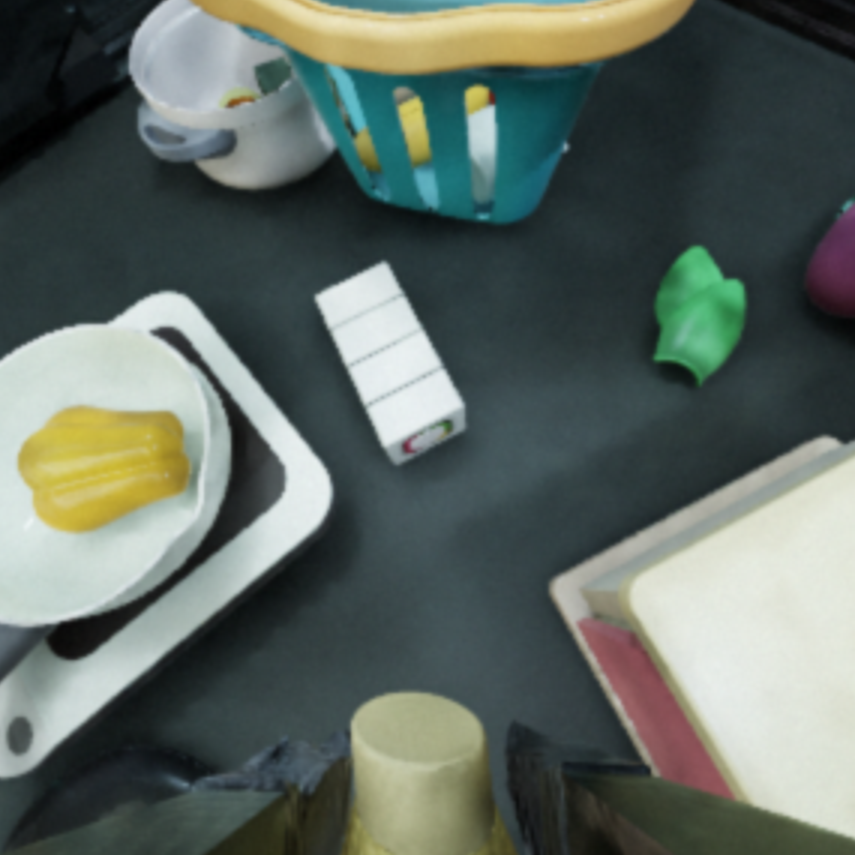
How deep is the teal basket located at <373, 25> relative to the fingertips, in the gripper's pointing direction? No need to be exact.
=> 0.04 meters
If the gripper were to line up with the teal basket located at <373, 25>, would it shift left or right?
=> left
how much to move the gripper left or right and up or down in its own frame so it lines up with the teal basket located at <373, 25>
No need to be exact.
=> left: 0.02 meters and up: 0.18 meters
